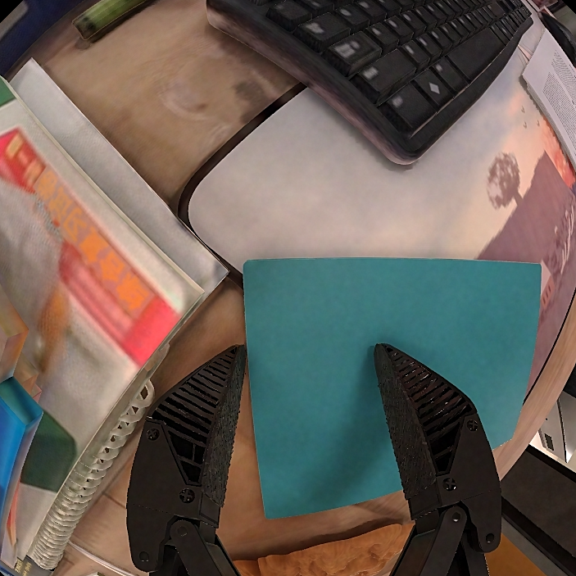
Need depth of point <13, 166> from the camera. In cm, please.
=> 6.4cm
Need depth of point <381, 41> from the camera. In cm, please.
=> 10.0cm
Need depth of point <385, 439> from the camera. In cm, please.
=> 13.5cm
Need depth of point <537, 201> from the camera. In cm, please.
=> 15.4cm
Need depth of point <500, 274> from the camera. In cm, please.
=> 14.1cm
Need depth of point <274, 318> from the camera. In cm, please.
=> 11.9cm
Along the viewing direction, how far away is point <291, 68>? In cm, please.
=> 11.0cm
